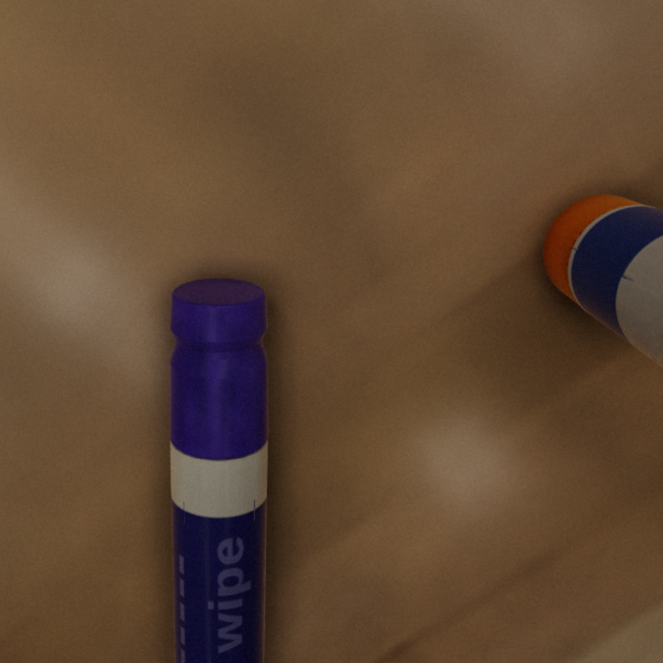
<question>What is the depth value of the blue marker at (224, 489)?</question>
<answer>Close to 14.3 centimetres.</answer>
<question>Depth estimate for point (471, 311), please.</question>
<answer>15.8 centimetres from the camera.</answer>
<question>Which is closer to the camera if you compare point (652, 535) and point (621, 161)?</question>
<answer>point (621, 161)</answer>
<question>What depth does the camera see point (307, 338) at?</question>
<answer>Approximately 15.5 centimetres.</answer>
